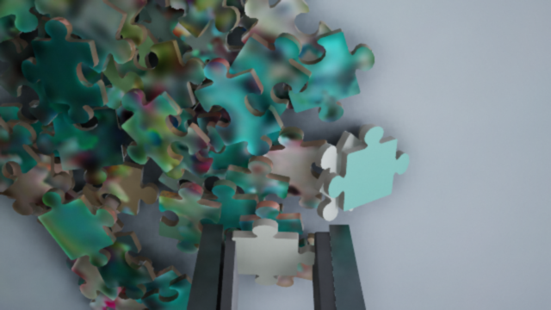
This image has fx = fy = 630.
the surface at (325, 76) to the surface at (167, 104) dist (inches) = 1.2
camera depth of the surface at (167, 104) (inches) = 4.7
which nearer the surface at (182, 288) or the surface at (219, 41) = surface at (219, 41)
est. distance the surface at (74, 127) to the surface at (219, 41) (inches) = 1.5
